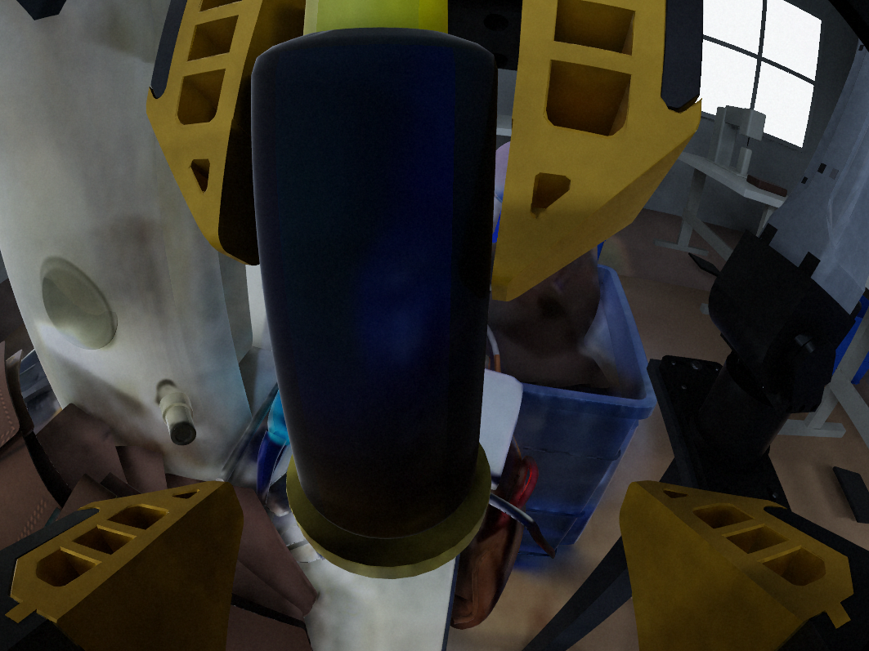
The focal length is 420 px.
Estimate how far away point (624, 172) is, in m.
0.05
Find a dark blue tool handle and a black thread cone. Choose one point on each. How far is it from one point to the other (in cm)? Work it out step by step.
Dark blue tool handle: at (268, 460), depth ~ 24.3 cm
Black thread cone: at (369, 122), depth ~ 4.2 cm
Offset across the image ~ 14.4 cm
Depth offset = 24.3 - 4.2 = 20.1 cm
Distance = sqrt(offset across the image**2 + depth offset**2) = sqrt(14.4**2 + 20.1**2) = 24.7 cm
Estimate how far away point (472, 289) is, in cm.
6.4
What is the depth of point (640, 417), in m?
0.57
